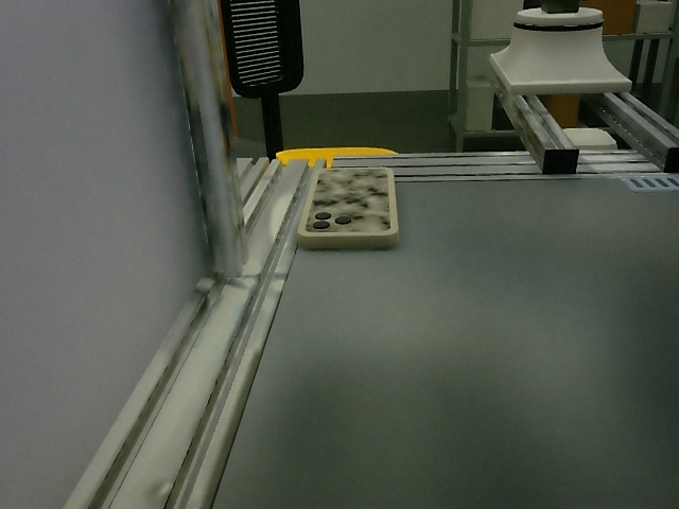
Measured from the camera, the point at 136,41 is 29.4 centimeters away.
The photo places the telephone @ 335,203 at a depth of 47.6 centimeters.
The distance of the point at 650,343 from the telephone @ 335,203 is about 25.5 centimeters.
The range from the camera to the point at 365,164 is 60.0 centimeters.
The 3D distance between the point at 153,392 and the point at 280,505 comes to 9.9 centimeters.
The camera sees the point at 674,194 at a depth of 49.4 centimeters.
